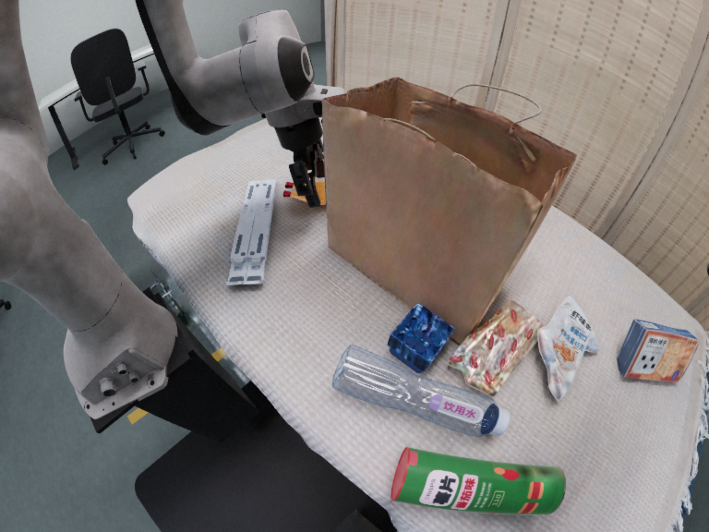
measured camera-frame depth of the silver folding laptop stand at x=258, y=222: 55.6 cm
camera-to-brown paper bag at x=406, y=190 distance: 33.8 cm
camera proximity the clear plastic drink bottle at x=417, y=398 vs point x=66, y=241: point x=66, y=241
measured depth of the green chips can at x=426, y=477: 26.5 cm
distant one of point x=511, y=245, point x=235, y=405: point x=235, y=405
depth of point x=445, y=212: 31.3 cm
